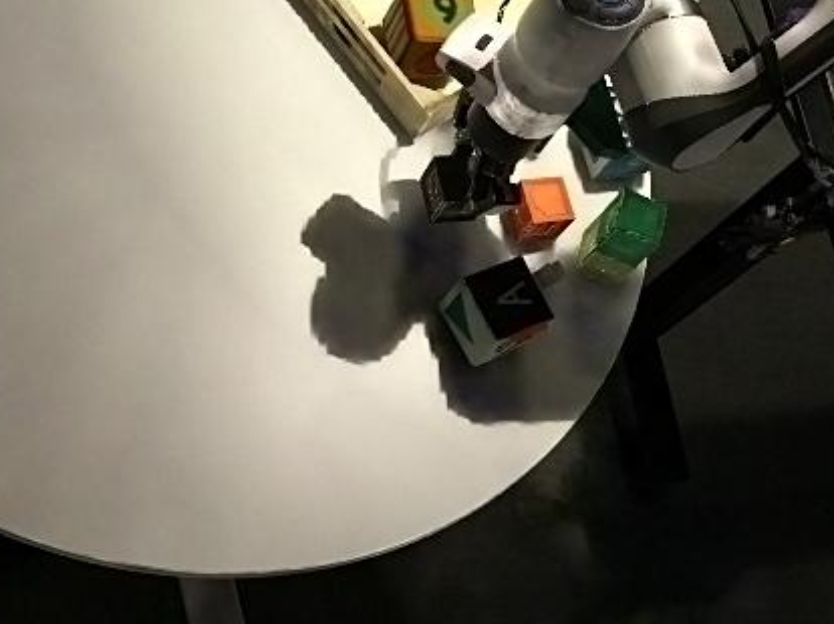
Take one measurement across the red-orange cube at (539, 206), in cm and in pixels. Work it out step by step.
Actual span ≈ 7.0 cm
Opposite edges: (536, 177), (543, 239)
Span in pixels = √((543 - 536)² + (239 - 177)²) = 62 px
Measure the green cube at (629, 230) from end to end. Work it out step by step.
Actual span ≈ 7.4 cm
Opposite edges: (617, 259), (644, 197)
Span in pixels = √((644 - 617)² + (259 - 197)²) = 68 px
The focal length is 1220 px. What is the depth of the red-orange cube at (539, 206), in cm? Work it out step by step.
Distance = focal length × actual span / span in pixels = 1220 × 7.0 / 62 = 137.7 cm
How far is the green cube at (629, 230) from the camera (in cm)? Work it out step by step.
Distance = focal length × actual span / span in pixels = 1220 × 7.4 / 68 = 132.8 cm
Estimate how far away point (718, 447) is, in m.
2.27
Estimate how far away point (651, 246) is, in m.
1.31
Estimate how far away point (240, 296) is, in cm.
123.1
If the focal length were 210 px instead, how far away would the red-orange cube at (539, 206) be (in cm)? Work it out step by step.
Distance = focal length × actual span / span in pixels = 210 × 7.0 / 62 = 23.7 cm
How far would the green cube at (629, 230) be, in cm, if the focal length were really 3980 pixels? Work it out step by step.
Distance = focal length × actual span / span in pixels = 3980 × 7.4 / 68 = 433.1 cm
